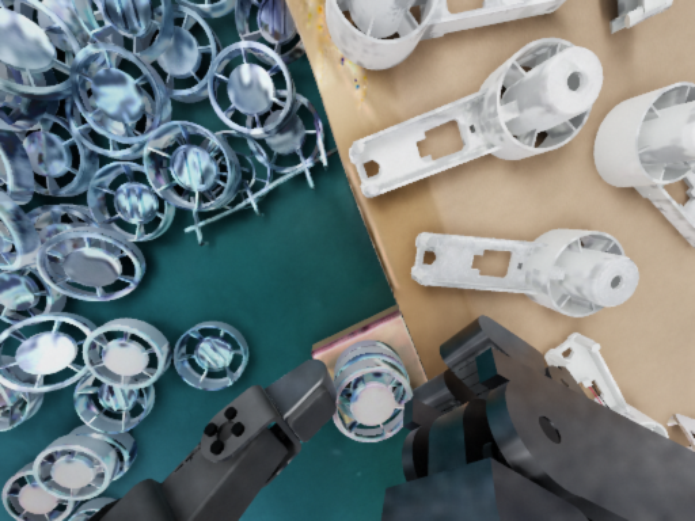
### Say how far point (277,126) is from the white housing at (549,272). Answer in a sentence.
The 3D distance between point (277,126) and the white housing at (549,272) comes to 138 millimetres.

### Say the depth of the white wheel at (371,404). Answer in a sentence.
Looking through the camera, the white wheel at (371,404) is about 118 millimetres away.

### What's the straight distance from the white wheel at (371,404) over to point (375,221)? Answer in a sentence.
The Euclidean distance from the white wheel at (371,404) to point (375,221) measures 85 millimetres.

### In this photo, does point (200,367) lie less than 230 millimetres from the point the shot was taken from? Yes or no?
yes

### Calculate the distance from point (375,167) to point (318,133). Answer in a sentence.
A straight line from point (375,167) to point (318,133) would be 41 millimetres long.

